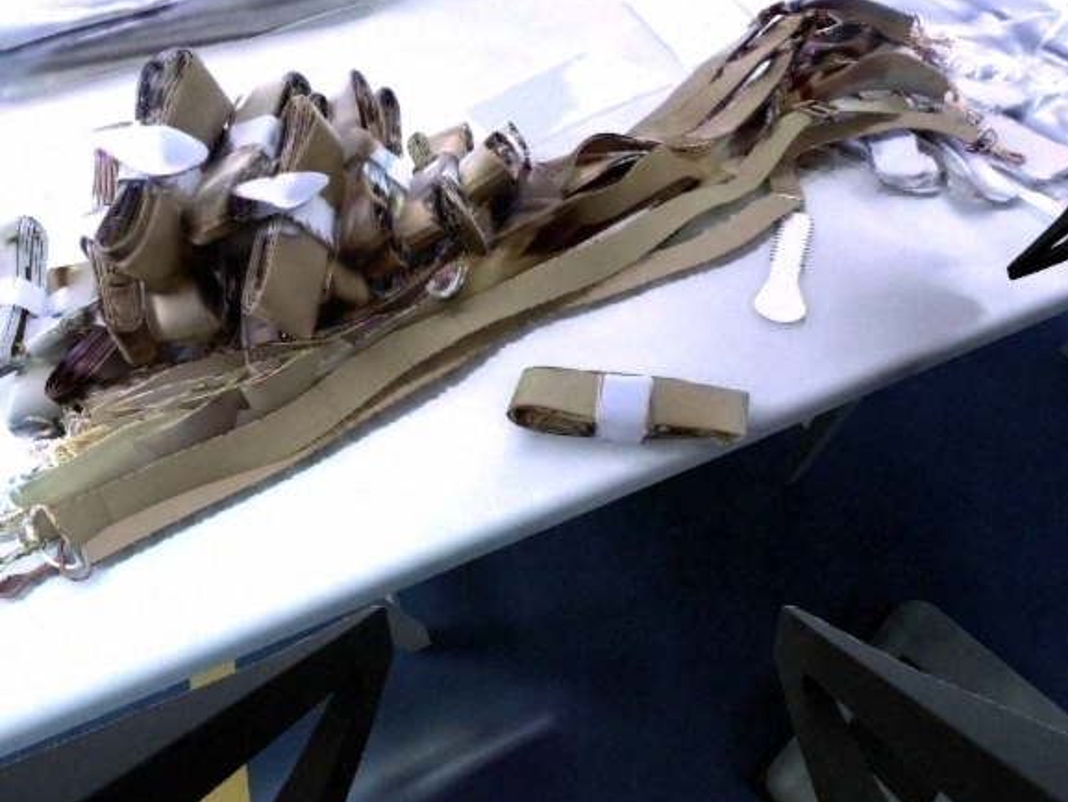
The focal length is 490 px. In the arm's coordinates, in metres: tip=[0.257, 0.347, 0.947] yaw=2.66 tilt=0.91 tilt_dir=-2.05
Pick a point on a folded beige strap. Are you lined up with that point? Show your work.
Folded beige strap: pixel (707, 408)
Spot straight below the gripper: (593, 732)
Error right in the image ≈ 0.095 m
Error up in the image ≈ 0.212 m
Image right, in the arm's axes = (cos(yaw), sin(yaw)) = (cos(2.66), sin(2.66)) = (-0.886, 0.463)
Image up, in the arm's axes = (-sin(yaw), cos(yaw)) = (-0.463, -0.886)
Move = error right · image right + error up · image up = 0.095 · (-0.886, 0.463) + 0.212 · (-0.463, -0.886) = (-0.182, -0.144) m
New position = tip + move = (0.257, 0.347) + (-0.182, -0.144) = (0.075, 0.203) m
Length of the move = √((-0.182)² + (-0.144)²) = 0.232 m
Lined up (within 0.02 m)? 0.232 ≥ 0.02, so no
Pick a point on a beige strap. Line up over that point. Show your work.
Beige strap: pixel (367, 375)
Spot straight below the gripper: (593, 732)
Error right in the image ≈ -0.188 m
Error up in the image ≈ 0.249 m
Image right, in the arm's axes = (cos(yaw), sin(yaw)) = (cos(2.66), sin(2.66)) = (-0.886, 0.463)
Image up, in the arm's axes = (-sin(yaw), cos(yaw)) = (-0.463, -0.886)
Move = error right · image right + error up · image up = -0.188 · (-0.886, 0.463) + 0.249 · (-0.463, -0.886) = (0.051, -0.308) m
New position = tip + move = (0.257, 0.347) + (0.051, -0.308) = (0.308, 0.039) m
Length of the move = √(0.051² + (-0.308)²) = 0.312 m
Lined up to begin with (within 0.02 m)? 0.312 ≥ 0.02, so no
